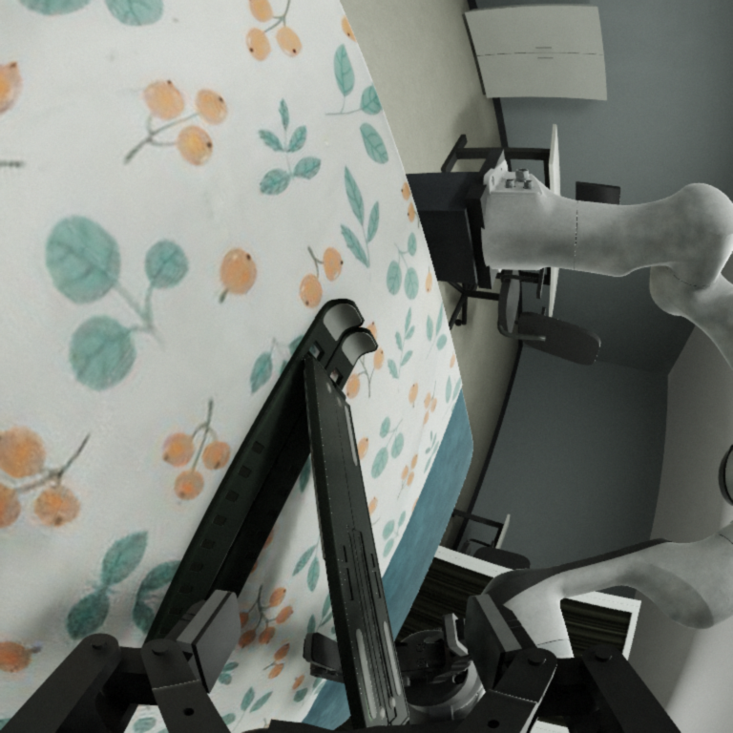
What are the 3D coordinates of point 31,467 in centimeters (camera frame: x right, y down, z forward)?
(-13.5, 4.0, 9.8)

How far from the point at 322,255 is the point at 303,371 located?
0.257 ft

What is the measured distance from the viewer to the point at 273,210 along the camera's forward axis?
189 millimetres

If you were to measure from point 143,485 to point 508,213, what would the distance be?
528 millimetres

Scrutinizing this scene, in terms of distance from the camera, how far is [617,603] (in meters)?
0.958

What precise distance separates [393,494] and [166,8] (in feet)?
1.580

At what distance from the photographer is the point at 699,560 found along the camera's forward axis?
234 mm

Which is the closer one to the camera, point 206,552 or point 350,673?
point 350,673

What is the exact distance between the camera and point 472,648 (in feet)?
0.316

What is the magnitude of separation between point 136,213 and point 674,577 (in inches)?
20.98

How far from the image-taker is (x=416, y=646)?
8.30 inches

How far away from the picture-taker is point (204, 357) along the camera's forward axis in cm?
17.1

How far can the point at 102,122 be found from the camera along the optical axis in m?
0.096

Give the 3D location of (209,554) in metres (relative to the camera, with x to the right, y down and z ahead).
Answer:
(-0.093, 0.112, 0.183)

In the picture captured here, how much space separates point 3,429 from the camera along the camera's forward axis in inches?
3.44

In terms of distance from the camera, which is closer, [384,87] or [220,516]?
[220,516]

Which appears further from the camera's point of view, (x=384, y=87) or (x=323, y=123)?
(x=384, y=87)

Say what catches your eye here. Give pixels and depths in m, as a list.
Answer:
- black folding stand (234,514): 0.197 m
